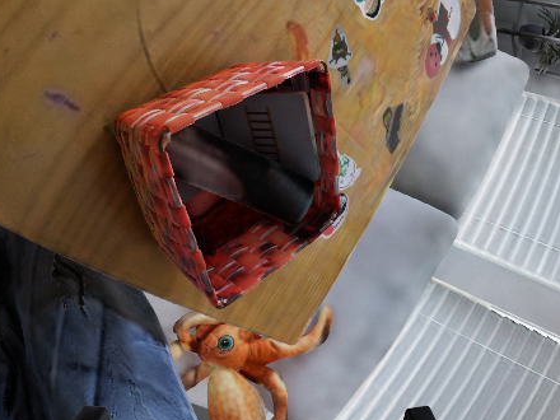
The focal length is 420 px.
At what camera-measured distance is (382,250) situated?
4.221ft

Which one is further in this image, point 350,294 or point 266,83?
point 350,294

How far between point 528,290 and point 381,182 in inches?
42.50

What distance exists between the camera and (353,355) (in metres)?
1.17

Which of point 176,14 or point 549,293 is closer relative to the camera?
point 176,14

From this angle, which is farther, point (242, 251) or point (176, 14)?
point (242, 251)

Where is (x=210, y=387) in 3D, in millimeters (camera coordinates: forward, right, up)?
(1015, -178, -464)

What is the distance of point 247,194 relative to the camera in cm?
29.0

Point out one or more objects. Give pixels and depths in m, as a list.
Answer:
- dark elongated box [278, 185]: 0.296 m
- red container [215, 220]: 0.333 m
- potted plant [553, 55]: 1.474 m

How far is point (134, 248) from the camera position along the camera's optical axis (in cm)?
29.9

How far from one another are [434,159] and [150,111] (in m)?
1.35

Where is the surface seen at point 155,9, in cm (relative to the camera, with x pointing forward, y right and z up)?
(24.5, -8.1, 13.2)

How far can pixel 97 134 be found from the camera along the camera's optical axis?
0.25m

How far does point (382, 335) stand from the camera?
1.19m

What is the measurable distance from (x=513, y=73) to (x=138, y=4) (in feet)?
5.73

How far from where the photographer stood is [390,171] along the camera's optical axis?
53.9 cm

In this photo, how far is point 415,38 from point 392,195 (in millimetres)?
956

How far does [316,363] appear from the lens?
1.17 meters
